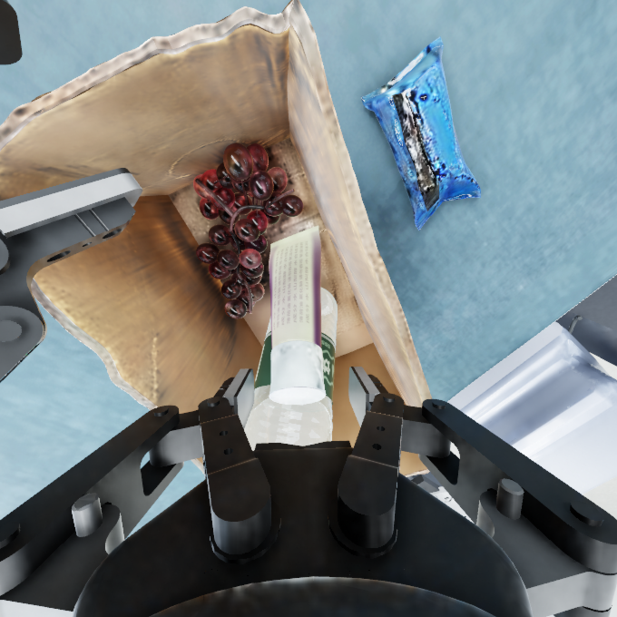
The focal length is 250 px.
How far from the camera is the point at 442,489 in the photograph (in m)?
0.427

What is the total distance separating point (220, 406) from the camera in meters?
0.101

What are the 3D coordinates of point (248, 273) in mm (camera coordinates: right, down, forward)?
(-54, -31, 226)

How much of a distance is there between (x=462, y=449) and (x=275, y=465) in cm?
6.1

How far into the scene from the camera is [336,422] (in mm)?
221

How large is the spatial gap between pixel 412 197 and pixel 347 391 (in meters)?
0.190

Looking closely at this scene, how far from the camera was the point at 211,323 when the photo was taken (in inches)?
8.41

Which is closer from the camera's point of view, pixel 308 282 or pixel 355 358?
pixel 308 282

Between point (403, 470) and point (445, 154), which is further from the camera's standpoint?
point (445, 154)

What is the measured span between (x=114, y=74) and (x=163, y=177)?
10.0 cm

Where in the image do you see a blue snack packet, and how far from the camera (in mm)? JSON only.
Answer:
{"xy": [425, 133], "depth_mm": 195}

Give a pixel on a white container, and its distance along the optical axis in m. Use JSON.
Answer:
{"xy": [288, 256], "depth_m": 0.212}

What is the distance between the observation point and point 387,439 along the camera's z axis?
73 mm

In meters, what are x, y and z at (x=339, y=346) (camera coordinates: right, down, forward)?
(0.036, 0.045, 0.298)

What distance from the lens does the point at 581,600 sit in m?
0.052

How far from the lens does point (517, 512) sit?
0.201 feet

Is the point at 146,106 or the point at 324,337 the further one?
the point at 324,337

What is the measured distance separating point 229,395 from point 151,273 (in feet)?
0.340

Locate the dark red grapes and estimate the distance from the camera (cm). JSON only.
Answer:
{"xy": [230, 205], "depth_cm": 20.7}

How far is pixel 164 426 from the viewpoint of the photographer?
0.090 metres
